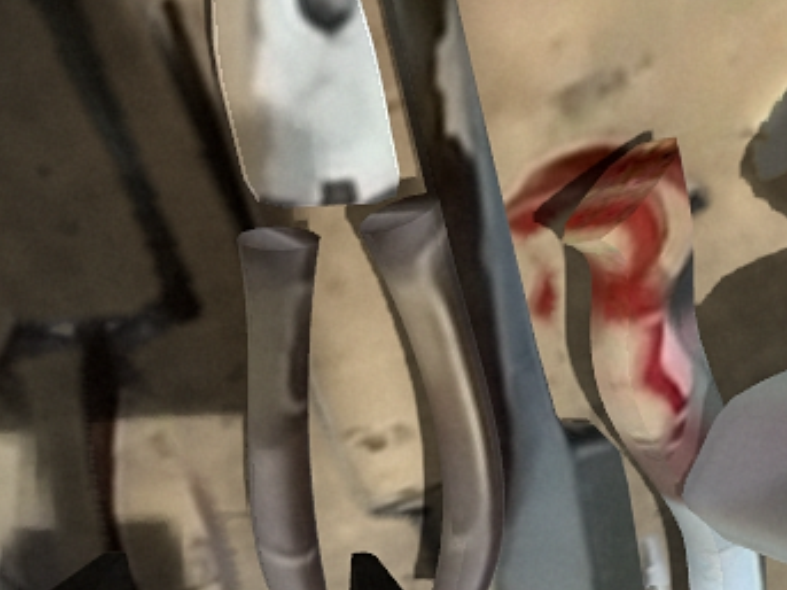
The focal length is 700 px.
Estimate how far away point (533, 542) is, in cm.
19.9
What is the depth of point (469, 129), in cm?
14.6
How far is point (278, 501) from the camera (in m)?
0.17
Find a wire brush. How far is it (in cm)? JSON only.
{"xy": [643, 382], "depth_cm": 16.6}
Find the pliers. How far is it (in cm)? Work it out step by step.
Location: (262, 40)
Opposite edges: (218, 76), (373, 45)
Span in pixels = sqrt((373 - 218)**2 + (76 - 45)**2) = 158 px
True span ~ 3.0 cm
Depth = focal length * true span / span in pixels = 700 * 3.0 / 158 = 13.3 cm
